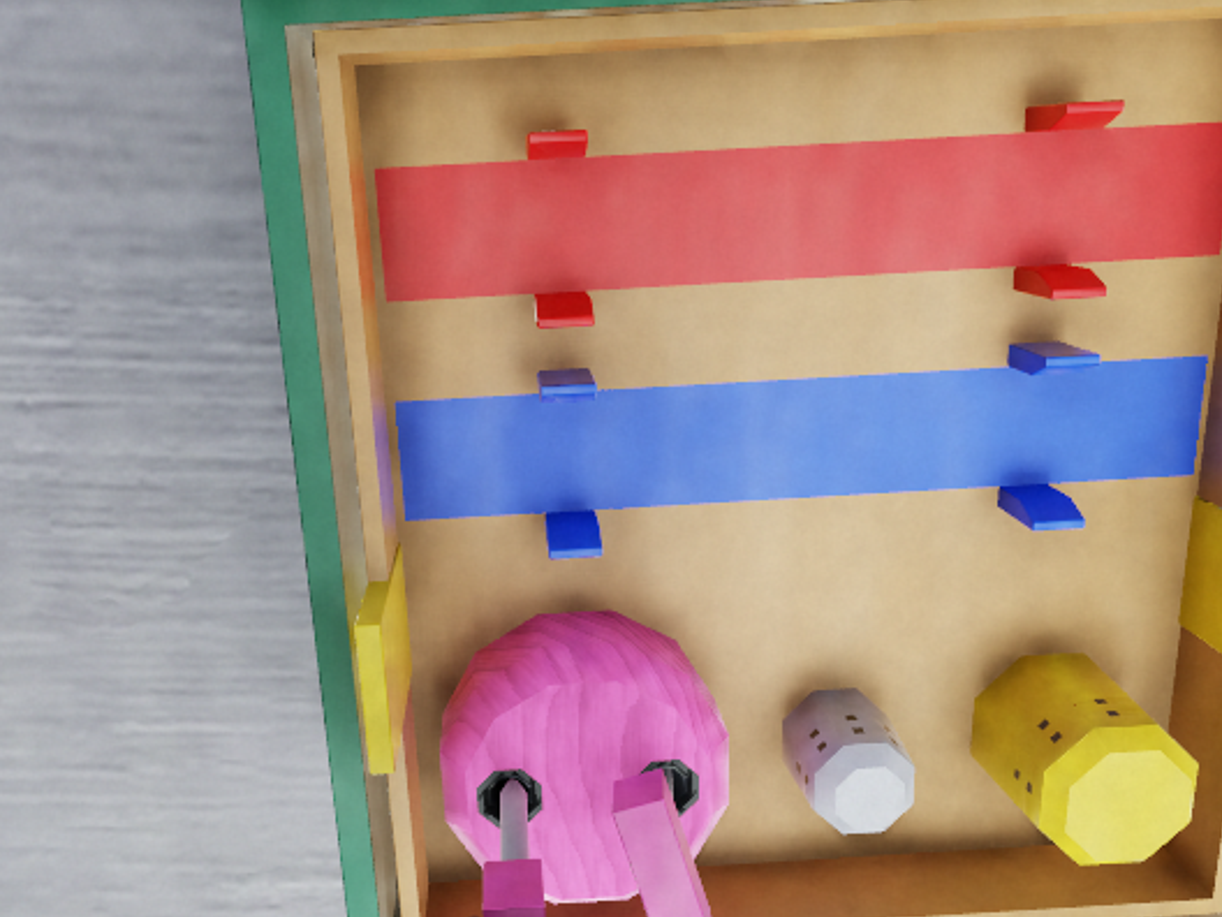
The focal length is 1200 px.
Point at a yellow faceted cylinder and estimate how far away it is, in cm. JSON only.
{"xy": [1056, 735], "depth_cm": 18.0}
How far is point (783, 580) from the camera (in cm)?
19.3
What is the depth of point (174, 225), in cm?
23.6
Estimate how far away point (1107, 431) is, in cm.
18.7
